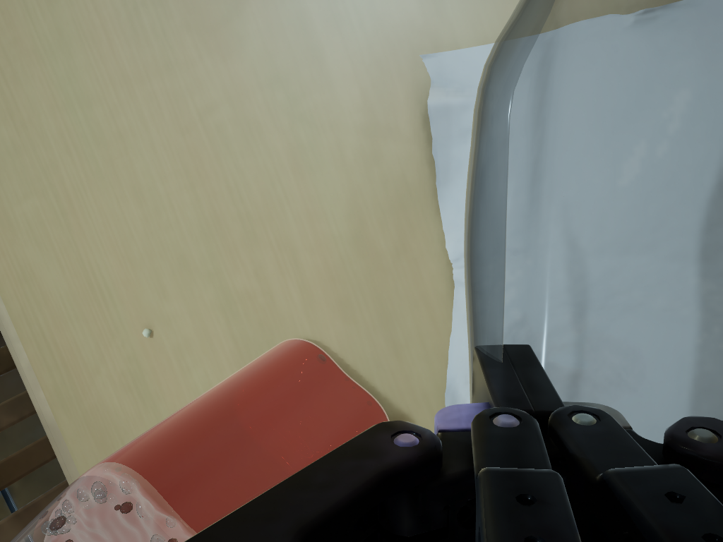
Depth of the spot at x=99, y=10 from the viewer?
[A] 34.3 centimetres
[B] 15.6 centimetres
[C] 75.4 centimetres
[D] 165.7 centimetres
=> A
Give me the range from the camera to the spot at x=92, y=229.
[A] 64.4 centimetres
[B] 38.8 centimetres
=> B
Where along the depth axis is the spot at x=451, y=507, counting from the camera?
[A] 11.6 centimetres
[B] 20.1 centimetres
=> A
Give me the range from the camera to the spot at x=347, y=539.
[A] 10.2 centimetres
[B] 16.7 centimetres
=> A
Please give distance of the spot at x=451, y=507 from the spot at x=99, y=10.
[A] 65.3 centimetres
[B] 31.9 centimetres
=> B
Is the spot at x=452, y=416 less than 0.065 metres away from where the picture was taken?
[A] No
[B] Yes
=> A
